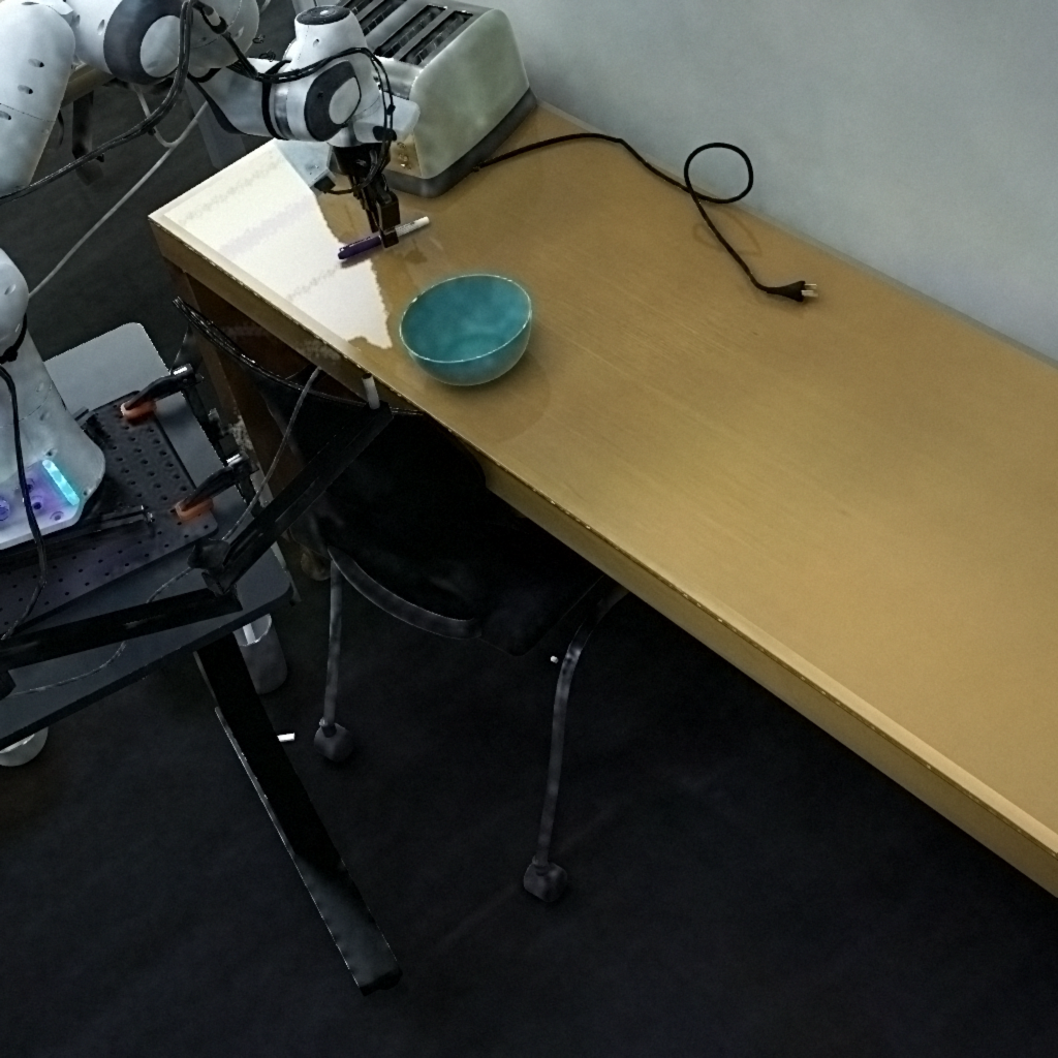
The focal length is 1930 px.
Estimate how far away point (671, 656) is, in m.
3.143
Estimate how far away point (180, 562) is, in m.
2.263
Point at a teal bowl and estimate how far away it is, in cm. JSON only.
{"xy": [463, 316], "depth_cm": 252.4}
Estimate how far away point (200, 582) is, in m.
2.235
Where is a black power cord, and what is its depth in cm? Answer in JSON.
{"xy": [800, 290], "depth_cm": 243.6}
